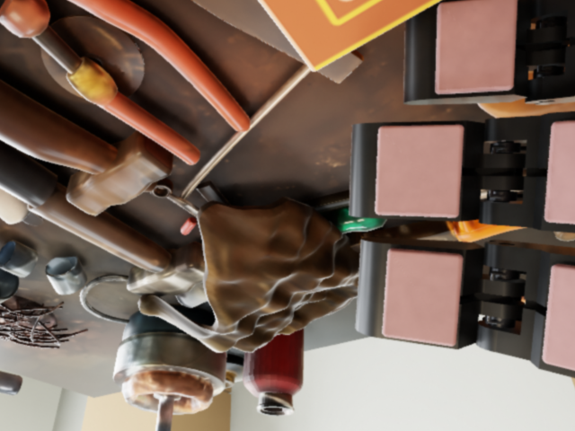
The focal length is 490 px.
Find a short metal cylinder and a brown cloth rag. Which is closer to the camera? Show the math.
Short metal cylinder: at (67, 279), depth ≈ 41.6 cm
Brown cloth rag: at (298, 272), depth ≈ 33.8 cm
Compare the depths: 33.8 < 41.6
Closer: brown cloth rag
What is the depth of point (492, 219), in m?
0.129
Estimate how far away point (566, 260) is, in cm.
11.2
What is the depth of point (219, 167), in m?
0.329
